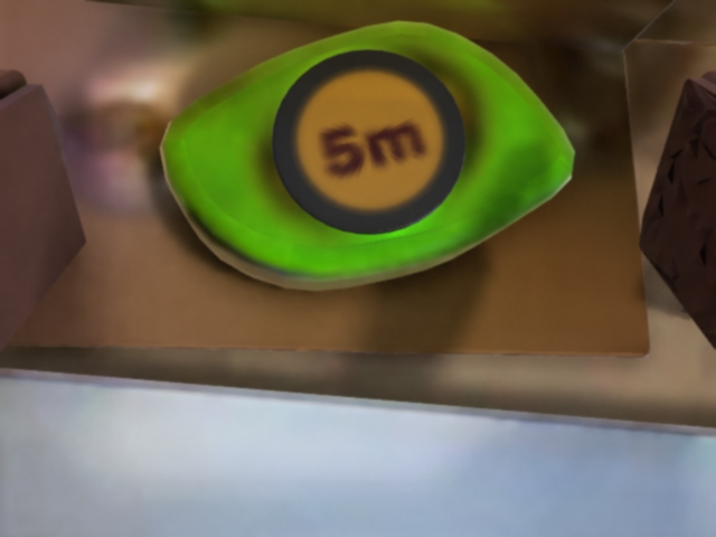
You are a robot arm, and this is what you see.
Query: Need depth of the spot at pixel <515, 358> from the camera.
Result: 13.8 cm.
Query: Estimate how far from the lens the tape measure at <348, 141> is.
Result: The camera is 10.8 cm from the tape measure at <348, 141>.
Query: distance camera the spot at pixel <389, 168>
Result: 10.8 cm from the camera.
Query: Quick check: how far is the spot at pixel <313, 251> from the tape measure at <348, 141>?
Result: Approximately 2.1 cm.
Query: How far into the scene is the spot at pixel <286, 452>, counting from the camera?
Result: 7.6 cm or so.
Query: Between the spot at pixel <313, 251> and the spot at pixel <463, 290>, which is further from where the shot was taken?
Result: My answer is the spot at pixel <463, 290>.
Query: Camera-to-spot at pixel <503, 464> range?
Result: Approximately 7.6 cm.
